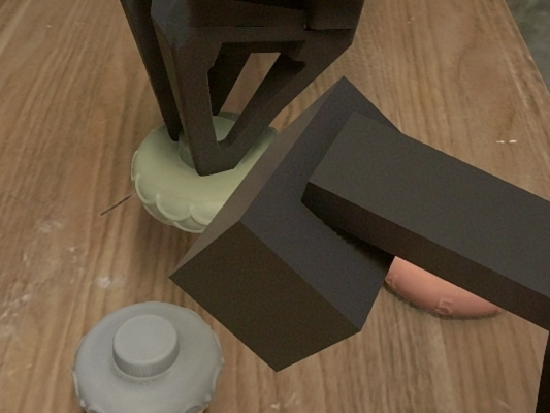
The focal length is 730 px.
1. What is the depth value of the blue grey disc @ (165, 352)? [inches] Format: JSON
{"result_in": 11}
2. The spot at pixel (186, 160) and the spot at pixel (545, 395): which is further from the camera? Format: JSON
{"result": "spot at pixel (186, 160)"}
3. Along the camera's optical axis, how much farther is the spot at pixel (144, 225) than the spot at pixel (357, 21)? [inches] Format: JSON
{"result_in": 6}
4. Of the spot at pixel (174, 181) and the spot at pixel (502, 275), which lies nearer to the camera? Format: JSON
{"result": "spot at pixel (502, 275)"}
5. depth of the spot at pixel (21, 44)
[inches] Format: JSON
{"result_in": 21}
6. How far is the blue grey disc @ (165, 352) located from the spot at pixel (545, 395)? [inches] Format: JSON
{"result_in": 6}
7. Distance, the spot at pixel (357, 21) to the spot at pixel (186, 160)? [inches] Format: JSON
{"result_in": 4}
